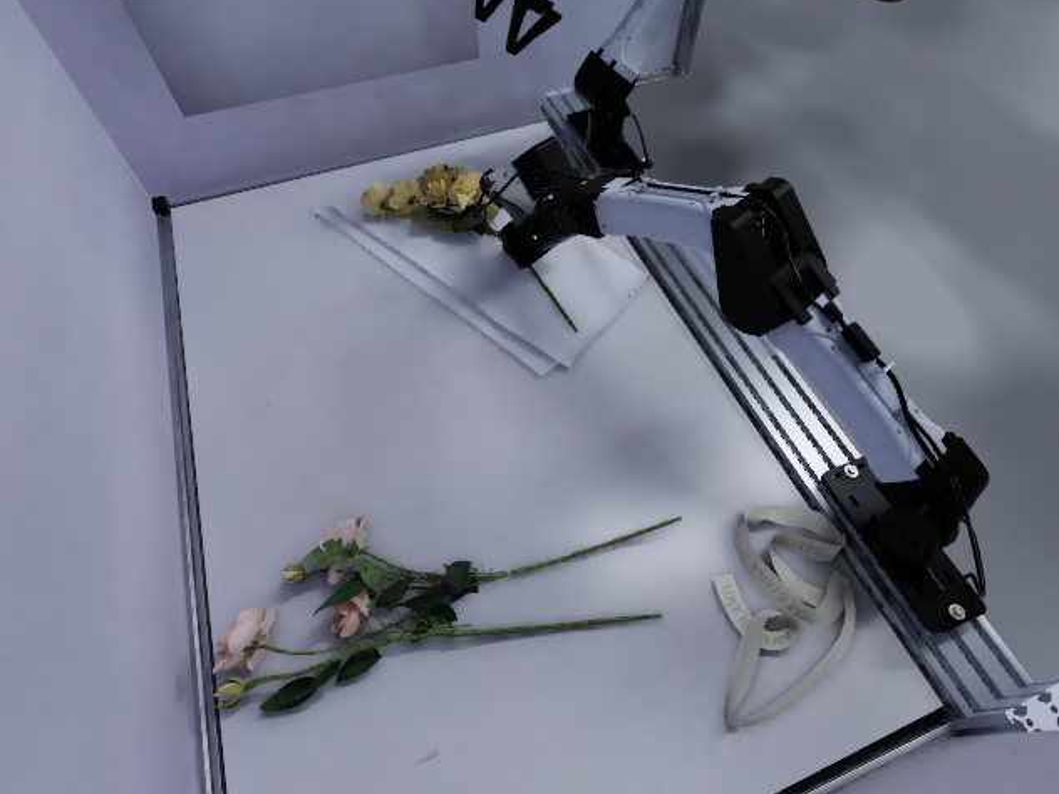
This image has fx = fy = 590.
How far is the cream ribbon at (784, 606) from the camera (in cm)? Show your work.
Actual size ≈ 21.8 cm
Edge pixels: (776, 506), (793, 705)
Size in the image = √((793 - 776)² + (705 - 506)²) = 200 px
Depth = focal length · actual size / size in the image = 590 · 21.8 / 200 = 64.3 cm
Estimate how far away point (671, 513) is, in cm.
72.6
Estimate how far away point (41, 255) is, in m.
0.616
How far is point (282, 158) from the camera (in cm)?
104.9
